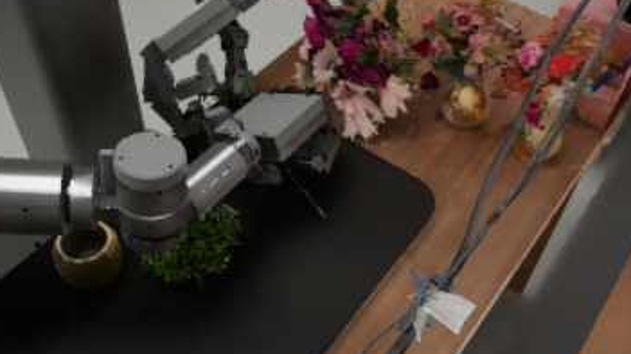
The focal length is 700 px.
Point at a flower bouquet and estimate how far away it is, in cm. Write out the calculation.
Pixel: (464, 26)
Endpoints: (431, 66), (501, 24)
Size in pixels = √((501 - 431)² + (66 - 24)²) = 82 px
True size ≈ 10.8 cm
Depth = focal length × true size / size in pixels = 700 × 10.8 / 82 = 92.2 cm
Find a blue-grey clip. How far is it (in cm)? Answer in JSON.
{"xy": [423, 322], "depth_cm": 71.2}
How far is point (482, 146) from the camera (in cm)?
105.2
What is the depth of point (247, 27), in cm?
239.5
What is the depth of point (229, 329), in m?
0.83
